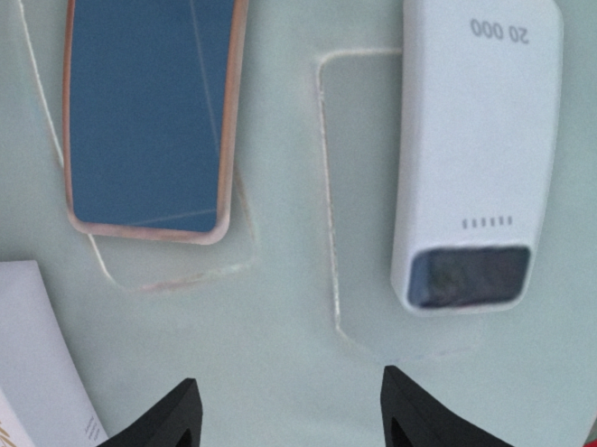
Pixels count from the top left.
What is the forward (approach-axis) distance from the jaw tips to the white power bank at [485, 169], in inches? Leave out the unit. 2.7
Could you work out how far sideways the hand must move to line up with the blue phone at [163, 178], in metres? left by 0.056
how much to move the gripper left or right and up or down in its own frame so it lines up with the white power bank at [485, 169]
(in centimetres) right by 8.1, then up by 5.0
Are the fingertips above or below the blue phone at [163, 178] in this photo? Below
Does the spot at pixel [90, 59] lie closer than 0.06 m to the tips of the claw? No
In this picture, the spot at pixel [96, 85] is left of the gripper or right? left
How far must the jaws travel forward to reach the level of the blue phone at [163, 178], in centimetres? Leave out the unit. 8.3
